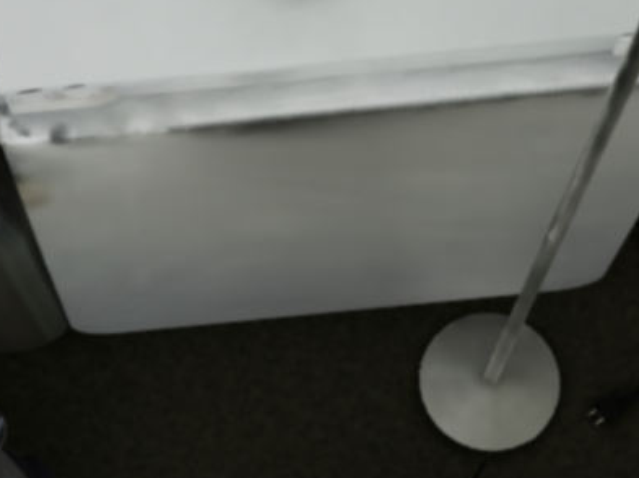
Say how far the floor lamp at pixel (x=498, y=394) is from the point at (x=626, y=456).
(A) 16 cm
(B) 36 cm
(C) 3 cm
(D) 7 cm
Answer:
(A)
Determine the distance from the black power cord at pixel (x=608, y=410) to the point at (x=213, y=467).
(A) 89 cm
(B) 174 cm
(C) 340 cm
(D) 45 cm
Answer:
(D)
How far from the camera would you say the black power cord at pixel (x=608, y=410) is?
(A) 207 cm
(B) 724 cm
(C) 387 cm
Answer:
(A)
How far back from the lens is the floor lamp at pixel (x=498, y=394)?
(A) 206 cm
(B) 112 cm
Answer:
(A)
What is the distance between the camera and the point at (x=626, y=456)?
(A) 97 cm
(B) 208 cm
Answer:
(B)
